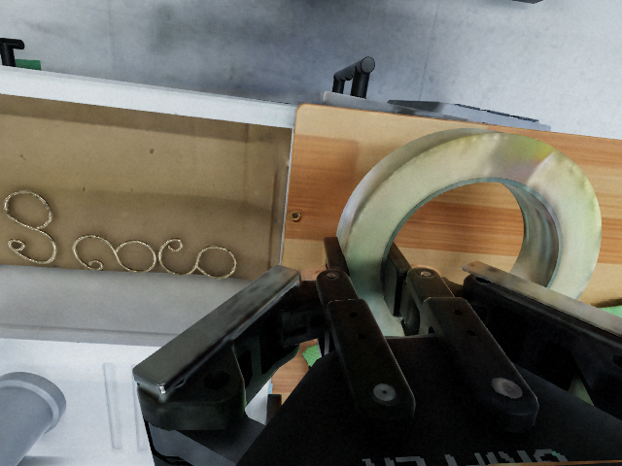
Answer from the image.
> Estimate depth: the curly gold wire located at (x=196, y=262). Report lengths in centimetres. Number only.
31.9
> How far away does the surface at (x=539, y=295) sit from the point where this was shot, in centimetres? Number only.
10.5
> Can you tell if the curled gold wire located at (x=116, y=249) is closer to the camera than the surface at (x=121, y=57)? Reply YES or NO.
YES
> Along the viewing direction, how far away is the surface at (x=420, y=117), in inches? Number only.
7.4
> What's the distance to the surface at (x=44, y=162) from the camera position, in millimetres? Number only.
268
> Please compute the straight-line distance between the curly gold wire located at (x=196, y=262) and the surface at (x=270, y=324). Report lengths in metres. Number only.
0.221
